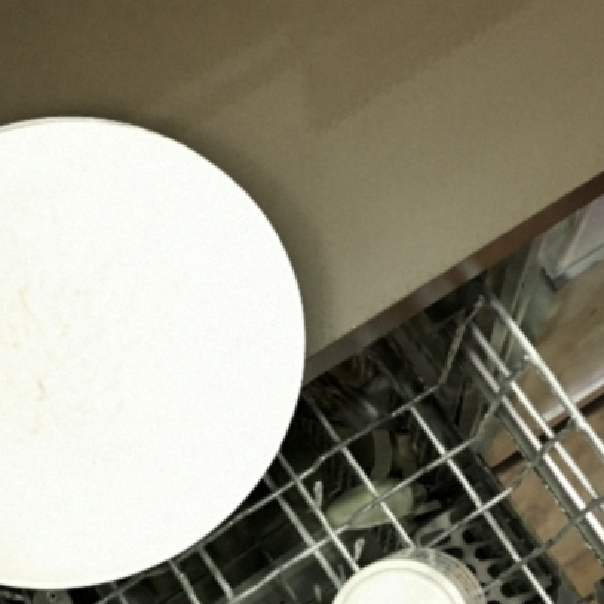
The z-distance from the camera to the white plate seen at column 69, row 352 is 26.1 in.
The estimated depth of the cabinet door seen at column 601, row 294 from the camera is 39.7 in.
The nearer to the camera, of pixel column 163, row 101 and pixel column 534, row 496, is pixel column 163, row 101.
